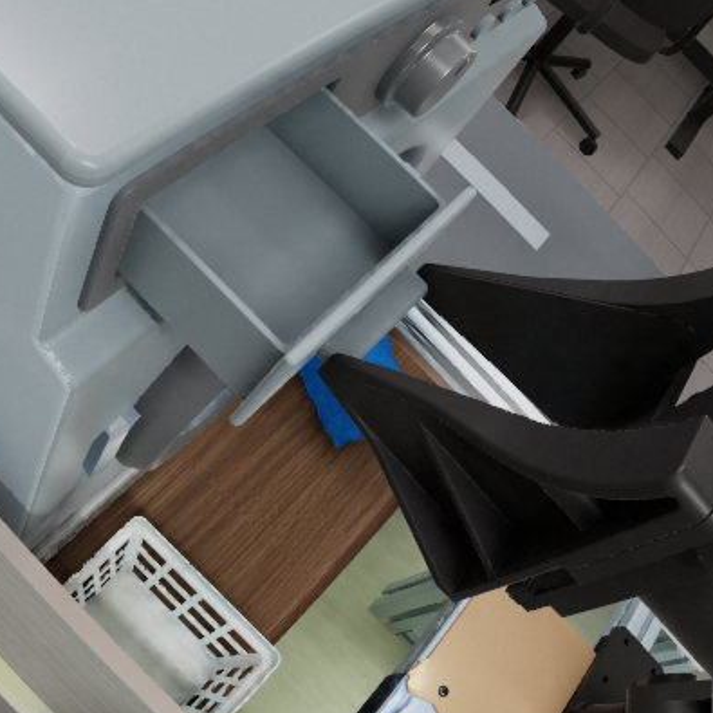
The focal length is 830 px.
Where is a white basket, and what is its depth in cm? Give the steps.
Location: (121, 616)
Endpoints: (99, 548), (248, 698)
Apparent span = √((248 − 99)² + (698 − 548)²) = 211 px
Real span ≈ 15.1 cm
Distance = focal length × real span ÷ apparent span = 830 × 15.1 ÷ 211 = 59.4 cm
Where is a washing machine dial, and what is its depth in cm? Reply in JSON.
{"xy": [437, 47], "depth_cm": 30.3}
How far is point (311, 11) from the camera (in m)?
0.23
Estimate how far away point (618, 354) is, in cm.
23.3
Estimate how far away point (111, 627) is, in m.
0.60
